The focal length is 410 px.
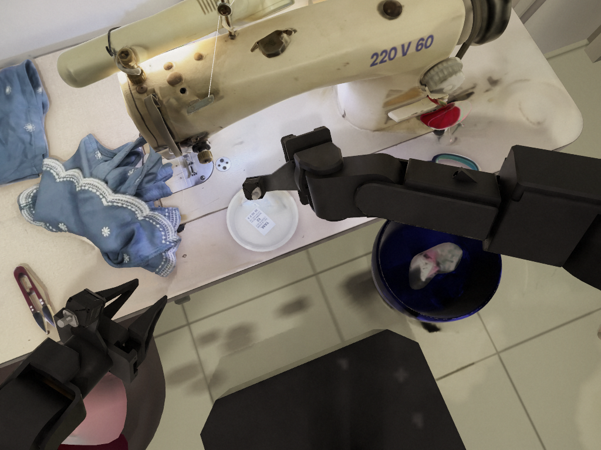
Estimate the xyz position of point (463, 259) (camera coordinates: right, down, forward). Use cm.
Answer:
(51.3, 10.8, 128.7)

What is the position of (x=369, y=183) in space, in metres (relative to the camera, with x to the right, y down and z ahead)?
(0.076, -0.046, 0.450)

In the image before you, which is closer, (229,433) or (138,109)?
(138,109)

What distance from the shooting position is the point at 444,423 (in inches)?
40.54

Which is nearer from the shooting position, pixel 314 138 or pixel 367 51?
pixel 367 51

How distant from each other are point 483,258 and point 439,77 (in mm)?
782

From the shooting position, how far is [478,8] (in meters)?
0.515

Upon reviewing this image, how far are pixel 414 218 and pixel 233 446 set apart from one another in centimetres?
84.3

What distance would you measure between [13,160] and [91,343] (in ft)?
1.266

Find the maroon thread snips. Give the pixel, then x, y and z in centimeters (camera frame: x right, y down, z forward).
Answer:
(21, 275), at (-41.8, 7.6, 61.3)

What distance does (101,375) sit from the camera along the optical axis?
447 millimetres

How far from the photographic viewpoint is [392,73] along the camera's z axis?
0.545m

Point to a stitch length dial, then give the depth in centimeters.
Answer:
(445,76), 54.7 centimeters

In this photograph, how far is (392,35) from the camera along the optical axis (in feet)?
1.591

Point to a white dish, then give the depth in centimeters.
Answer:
(274, 208), 64.6 centimeters

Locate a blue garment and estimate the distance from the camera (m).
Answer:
[121,195], 0.602 m

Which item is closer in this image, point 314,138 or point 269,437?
point 314,138

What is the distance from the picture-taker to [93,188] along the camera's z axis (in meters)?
0.599

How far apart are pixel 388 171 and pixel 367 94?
17.8 centimetres

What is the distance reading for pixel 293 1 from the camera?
1.517 ft

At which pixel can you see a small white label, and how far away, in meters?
(259, 217), 0.640 meters

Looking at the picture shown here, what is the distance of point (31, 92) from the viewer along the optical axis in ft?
2.224
